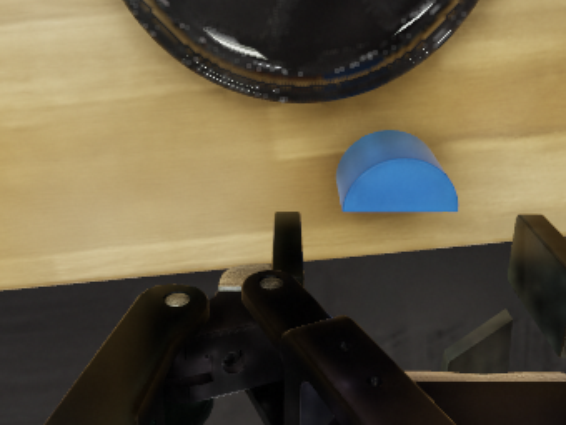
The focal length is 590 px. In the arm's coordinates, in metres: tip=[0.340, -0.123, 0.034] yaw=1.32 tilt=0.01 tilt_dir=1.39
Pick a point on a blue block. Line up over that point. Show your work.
Blue block: pixel (388, 185)
Where the gripper would land: (382, 184)
Gap right in the picture ≈ -0.004 m
Gap up in the picture ≈ 0.010 m
Picture right, in the arm's axes = (cos(yaw), sin(yaw)) = (cos(1.32), sin(1.32)) = (0.248, 0.969)
Picture up, in the arm's axes = (-sin(yaw), cos(yaw)) = (-0.969, 0.248)
Move = gap right * picture right + gap up * picture up = -0.004 * (0.248, 0.969) + 0.010 * (-0.969, 0.248) = (-0.011, -0.001) m
Target = tip + move = (0.340, -0.123) + (-0.011, -0.001) = (0.329, -0.124) m
Length of the move = sqrt((-0.011)^2 + (-0.001)^2) = 0.011 m
Lined up already (within 0.02 m)? 0.011 < 0.02, so yes
